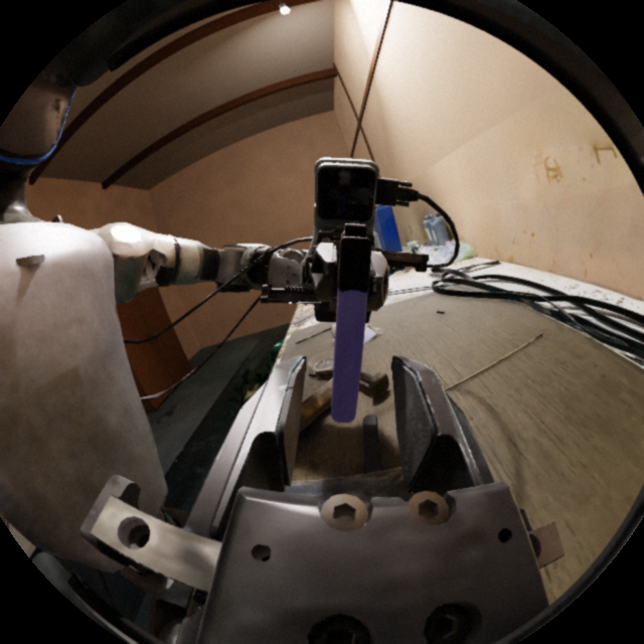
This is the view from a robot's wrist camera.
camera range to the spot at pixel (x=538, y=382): 216 mm
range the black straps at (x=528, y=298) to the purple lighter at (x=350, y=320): 496 mm
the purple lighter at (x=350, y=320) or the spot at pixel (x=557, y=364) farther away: the spot at pixel (x=557, y=364)
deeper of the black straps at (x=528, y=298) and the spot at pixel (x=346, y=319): the black straps at (x=528, y=298)
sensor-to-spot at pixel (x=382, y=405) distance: 294 mm
